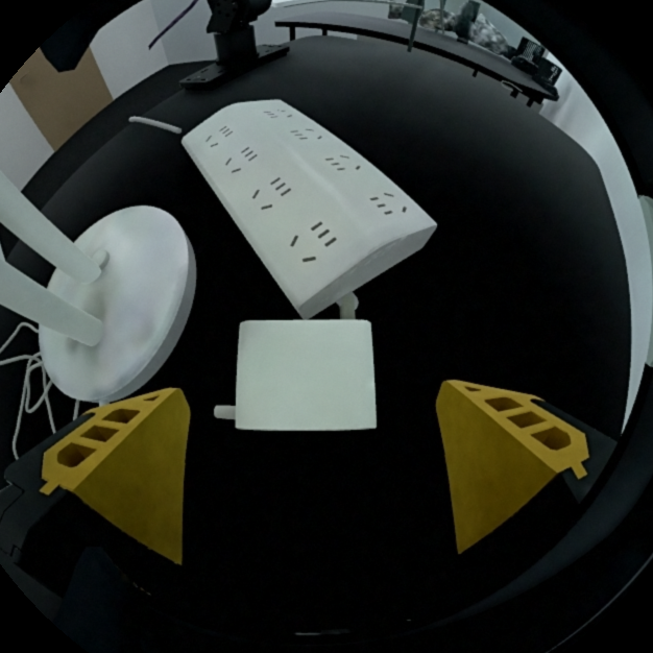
The estimated depth of the white power strip at pixel (254, 146) from the camera is 16.1 cm.
Taking depth into account, pixel (145, 151) and the white plug adapter at pixel (340, 387) are 31.7 cm apart.
The z-distance from the camera to pixel (169, 421) is 7.9 cm.
The distance of the white desk lamp at pixel (107, 321) from the white power strip at pixel (254, 146) is about 15.4 cm.
In this image, the depth of the white desk lamp at pixel (107, 321) is roughly 13.9 cm.
Of pixel (145, 151) and the white plug adapter at pixel (340, 387), the one with the larger depth is pixel (145, 151).
When pixel (578, 231) and pixel (429, 344) are compared by camera distance, the farther is pixel (578, 231).
In this image, the depth of pixel (187, 543) is roughly 11.4 cm.
